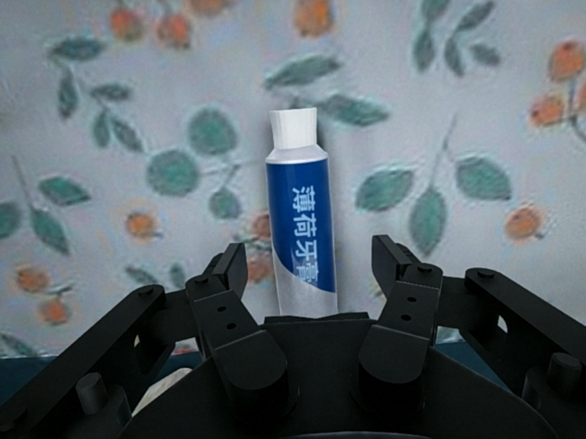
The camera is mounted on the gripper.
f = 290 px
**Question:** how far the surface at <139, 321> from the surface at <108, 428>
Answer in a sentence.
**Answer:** The distance of the surface at <139, 321> from the surface at <108, 428> is about 3.1 centimeters.

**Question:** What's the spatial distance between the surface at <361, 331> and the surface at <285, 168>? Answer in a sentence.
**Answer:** The surface at <285, 168> lies at a distance from the surface at <361, 331> of about 10.0 centimeters.

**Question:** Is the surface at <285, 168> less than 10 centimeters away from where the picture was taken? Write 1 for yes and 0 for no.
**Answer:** 0

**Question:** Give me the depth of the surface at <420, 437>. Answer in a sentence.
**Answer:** The surface at <420, 437> has a depth from the camera of 2.7 centimeters.

